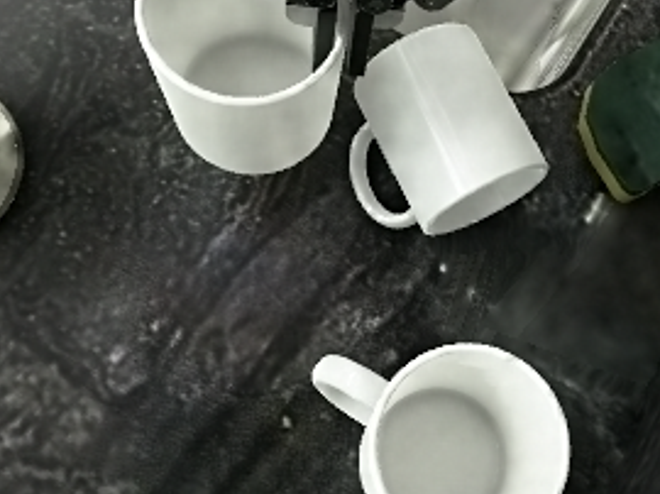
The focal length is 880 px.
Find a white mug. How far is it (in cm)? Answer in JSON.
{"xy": [433, 480], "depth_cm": 41.3}
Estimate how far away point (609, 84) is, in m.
0.49
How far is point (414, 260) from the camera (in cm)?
45.3
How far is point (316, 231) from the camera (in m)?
0.45
